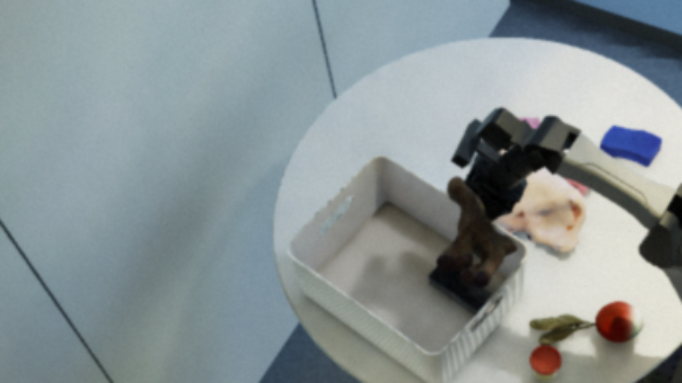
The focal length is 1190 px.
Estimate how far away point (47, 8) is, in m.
2.09
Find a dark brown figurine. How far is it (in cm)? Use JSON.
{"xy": [461, 256], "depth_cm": 211.9}
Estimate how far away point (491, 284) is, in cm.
235.3
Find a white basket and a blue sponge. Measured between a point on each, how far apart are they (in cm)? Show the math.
White basket: pixel (439, 335), depth ≈ 231.1 cm
Blue sponge: pixel (643, 145), depth ≈ 244.4 cm
Offset in the image plane ≈ 57.3 cm
Depth offset = 244.4 - 231.1 = 13.3 cm
Total distance = sqrt(offset in the image plane^2 + depth offset^2) = sqrt(57.3^2 + 13.3^2) = 58.8 cm
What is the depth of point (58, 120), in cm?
223.9
